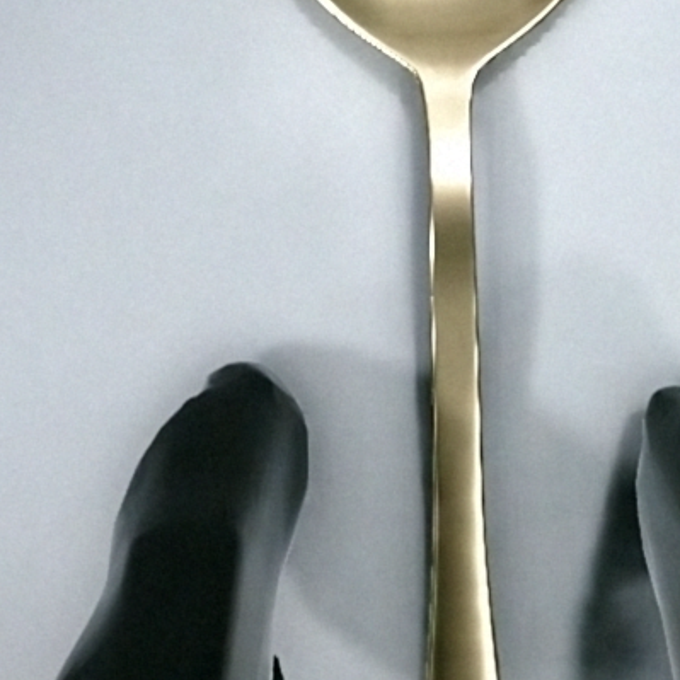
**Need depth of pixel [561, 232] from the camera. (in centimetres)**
13.3 centimetres

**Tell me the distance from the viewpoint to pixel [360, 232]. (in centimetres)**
13.5 centimetres

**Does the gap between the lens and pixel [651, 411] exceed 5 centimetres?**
yes

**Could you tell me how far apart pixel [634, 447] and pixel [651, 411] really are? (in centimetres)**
1.1 centimetres

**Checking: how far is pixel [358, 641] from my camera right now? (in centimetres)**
14.1 centimetres

